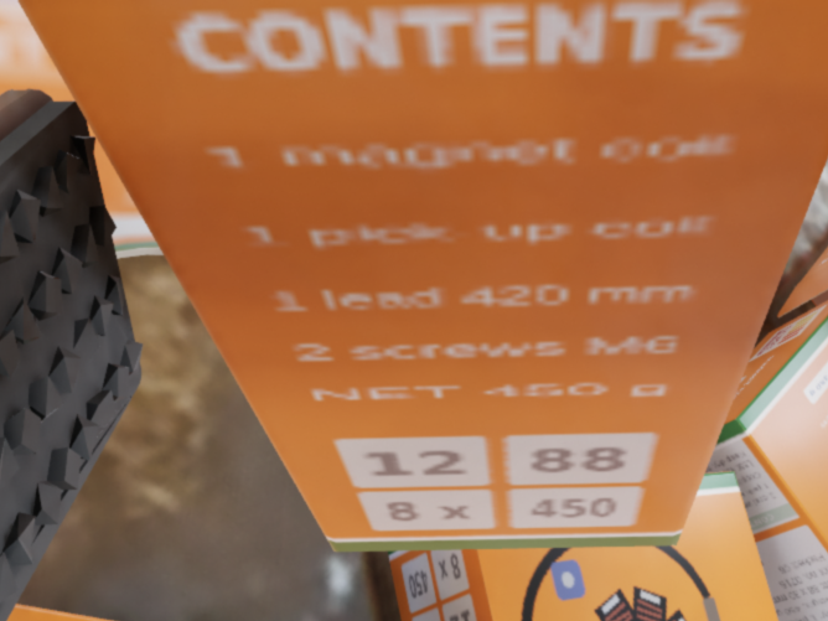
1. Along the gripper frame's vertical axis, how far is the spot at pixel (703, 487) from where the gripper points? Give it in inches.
down: 6.5 inches
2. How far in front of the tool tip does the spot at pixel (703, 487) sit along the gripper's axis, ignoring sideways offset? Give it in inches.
roughly 7.4 inches
